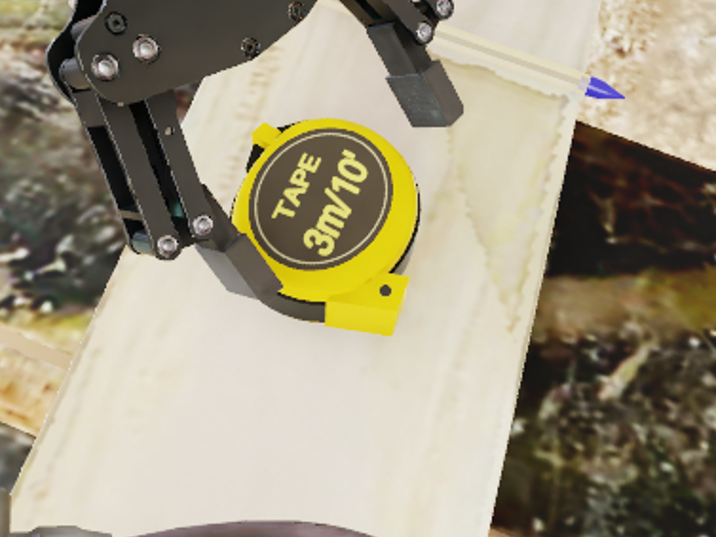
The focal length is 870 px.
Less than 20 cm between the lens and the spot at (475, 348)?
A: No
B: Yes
A
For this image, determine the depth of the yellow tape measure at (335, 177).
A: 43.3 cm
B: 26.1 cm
B
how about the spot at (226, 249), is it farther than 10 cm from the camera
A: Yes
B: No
A
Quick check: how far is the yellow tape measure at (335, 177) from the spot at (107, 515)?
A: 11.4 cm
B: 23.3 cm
A
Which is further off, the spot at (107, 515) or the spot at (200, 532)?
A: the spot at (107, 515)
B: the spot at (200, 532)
A
